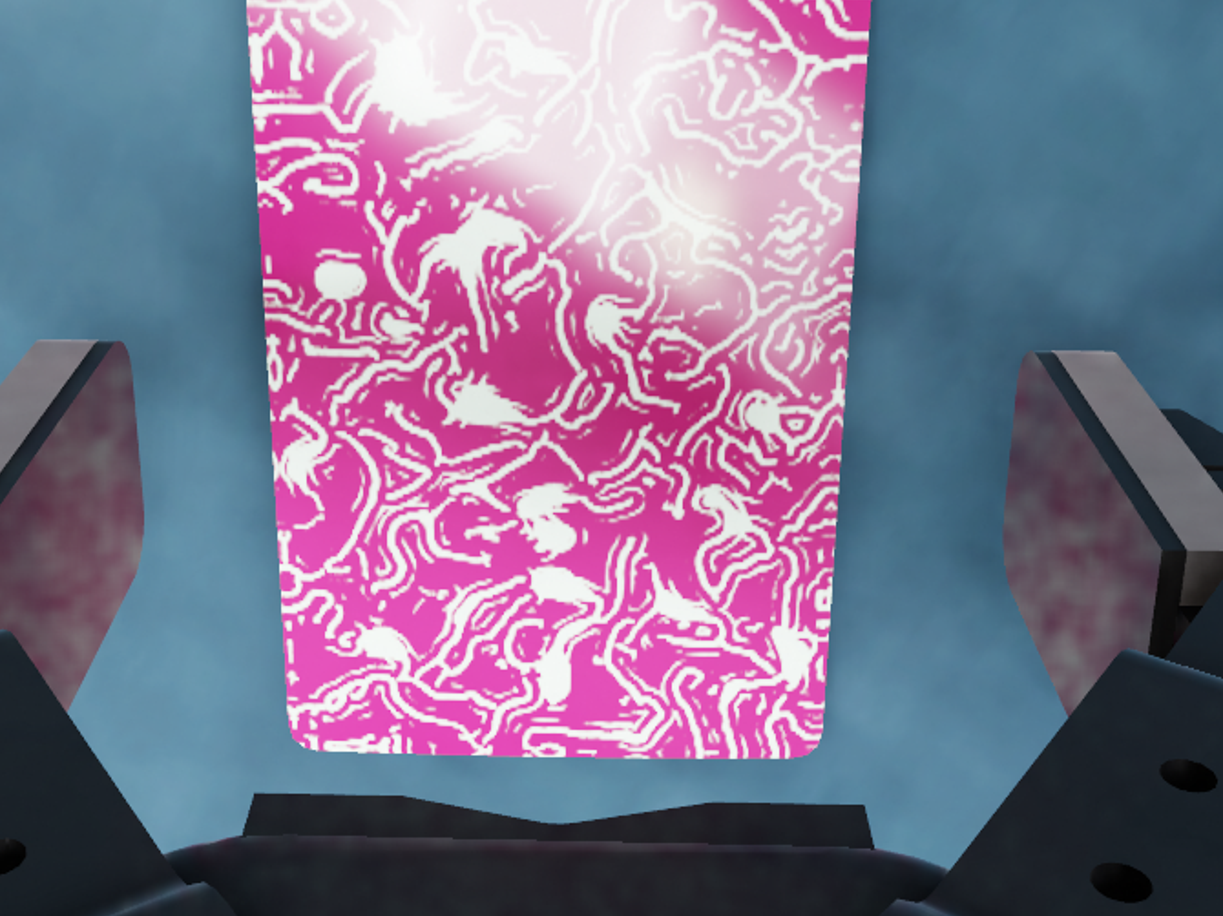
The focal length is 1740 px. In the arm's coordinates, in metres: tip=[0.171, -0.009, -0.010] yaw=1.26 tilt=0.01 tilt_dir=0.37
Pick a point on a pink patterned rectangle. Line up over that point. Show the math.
Pink patterned rectangle: pixel (460, 398)
Spot straight below the gripper: (571, 363)
Error right in the picture: about -0.010 m
Error up in the picture: about -0.004 m
Picture right, in the arm's axes = (cos(yaw), sin(yaw)) = (cos(1.26), sin(1.26)) = (0.306, 0.952)
Picture up, in the arm's axes = (-sin(yaw), cos(yaw)) = (-0.952, 0.306)
Move = error right * picture right + error up * picture up = -0.010 * (0.306, 0.952) + (-0.004) * (-0.952, 0.306) = (0.001, -0.011) m
New position = tip + move = (0.171, -0.009) + (0.001, -0.011) = (0.172, -0.020) m
Distance to move = sqrt(0.001^2 + (-0.011)^2) = 0.011 m
Already lined up (within 0.02 m)? 0.011 < 0.02, so yes
